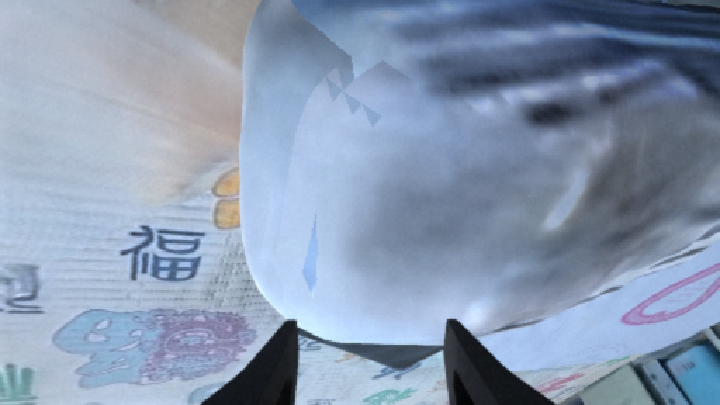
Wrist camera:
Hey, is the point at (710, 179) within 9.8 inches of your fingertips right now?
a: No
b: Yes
b
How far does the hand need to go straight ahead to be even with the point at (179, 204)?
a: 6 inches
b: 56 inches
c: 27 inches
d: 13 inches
a
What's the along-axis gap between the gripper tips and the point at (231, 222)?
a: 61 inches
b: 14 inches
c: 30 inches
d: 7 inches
d
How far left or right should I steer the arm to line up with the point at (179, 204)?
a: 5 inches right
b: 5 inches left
b
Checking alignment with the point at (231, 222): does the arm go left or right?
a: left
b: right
a
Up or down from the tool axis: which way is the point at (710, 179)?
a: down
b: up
b
